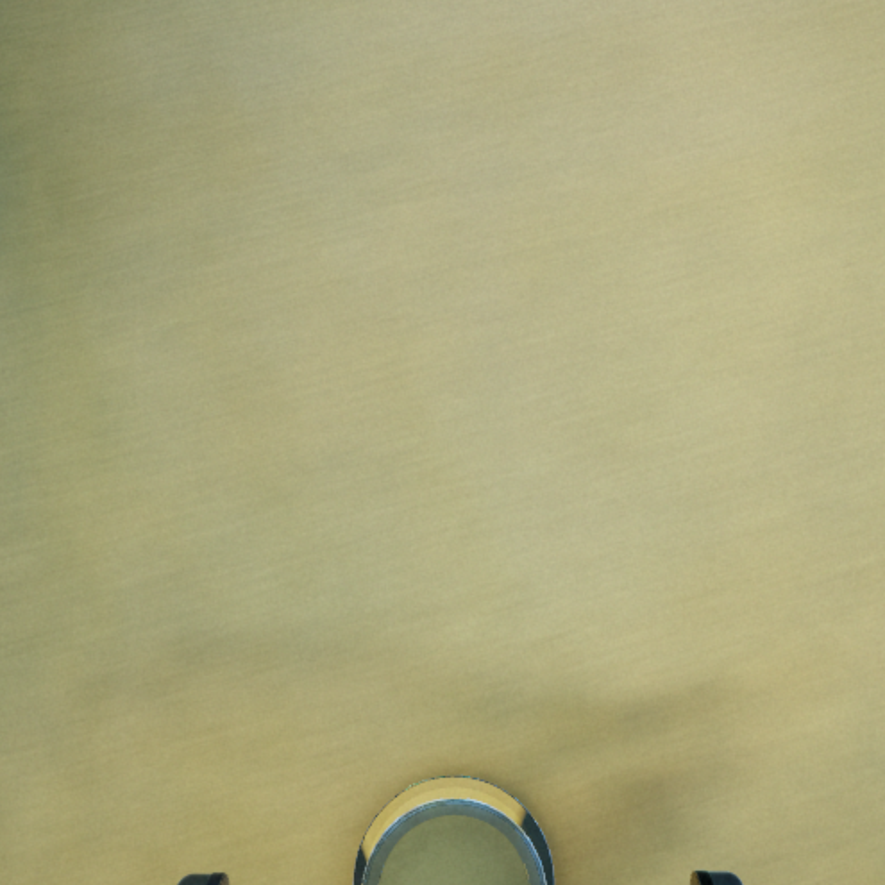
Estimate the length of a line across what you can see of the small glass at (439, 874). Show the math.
Real size: about 4.5 cm
Endpoints: (354, 874), (554, 874)
Size in the image = 554 - 354 = 200 px
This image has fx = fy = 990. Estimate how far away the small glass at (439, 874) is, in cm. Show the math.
Depth = focal length * real size / size in the image = 990 * 4.5 / 200 = 22.3 cm
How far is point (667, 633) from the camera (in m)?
0.264
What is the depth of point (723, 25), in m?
0.329
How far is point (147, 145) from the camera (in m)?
0.312
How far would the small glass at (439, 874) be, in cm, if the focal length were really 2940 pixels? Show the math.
Depth = focal length * real size / size in the image = 2940 * 4.5 / 200 = 66.2 cm
